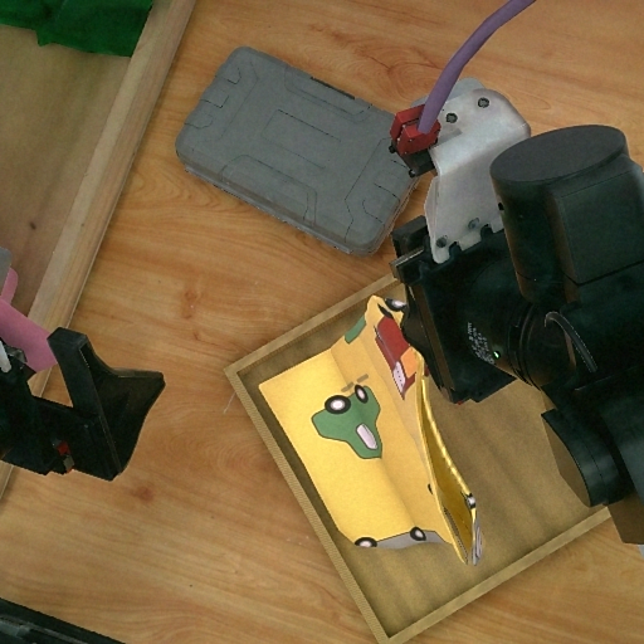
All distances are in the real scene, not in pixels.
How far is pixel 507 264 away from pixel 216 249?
467 millimetres

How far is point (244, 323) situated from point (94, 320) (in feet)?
0.432

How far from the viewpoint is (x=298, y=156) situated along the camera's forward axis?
92.8 centimetres

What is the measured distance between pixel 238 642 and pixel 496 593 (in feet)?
0.680

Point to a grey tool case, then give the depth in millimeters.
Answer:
(342, 165), 924 millimeters

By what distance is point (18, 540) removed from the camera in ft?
2.959

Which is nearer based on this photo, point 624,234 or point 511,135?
point 624,234

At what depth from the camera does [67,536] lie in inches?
35.42

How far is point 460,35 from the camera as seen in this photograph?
3.299 feet

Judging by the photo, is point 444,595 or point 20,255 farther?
point 20,255

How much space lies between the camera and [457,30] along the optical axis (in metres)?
1.007

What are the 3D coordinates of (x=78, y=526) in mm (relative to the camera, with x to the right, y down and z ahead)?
(-201, 168, 901)

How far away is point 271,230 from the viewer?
964 millimetres

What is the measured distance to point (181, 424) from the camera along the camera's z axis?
920 mm

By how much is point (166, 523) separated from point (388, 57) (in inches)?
18.21

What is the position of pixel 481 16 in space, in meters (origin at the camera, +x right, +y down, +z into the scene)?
(0.147, -0.281, 1.010)

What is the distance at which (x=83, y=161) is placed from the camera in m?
0.987

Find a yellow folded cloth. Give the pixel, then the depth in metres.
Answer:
(400, 468), 0.836 metres

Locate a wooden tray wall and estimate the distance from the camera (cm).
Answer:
(367, 293), 91.4 cm
